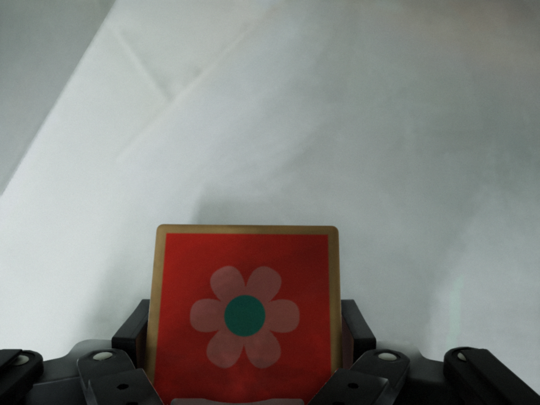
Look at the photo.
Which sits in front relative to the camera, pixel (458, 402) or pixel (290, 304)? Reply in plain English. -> When pixel (458, 402) and pixel (290, 304) are compared by distance to the camera, the closer is pixel (458, 402).
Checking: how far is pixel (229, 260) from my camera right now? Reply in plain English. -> The scene depth at pixel (229, 260) is 0.172 metres.
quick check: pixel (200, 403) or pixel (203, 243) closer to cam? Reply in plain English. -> Comparing pixel (200, 403) and pixel (203, 243), the smaller distance from the camera belongs to pixel (200, 403).
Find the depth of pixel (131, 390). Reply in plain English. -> The distance between the lens and pixel (131, 390) is 0.123 metres.
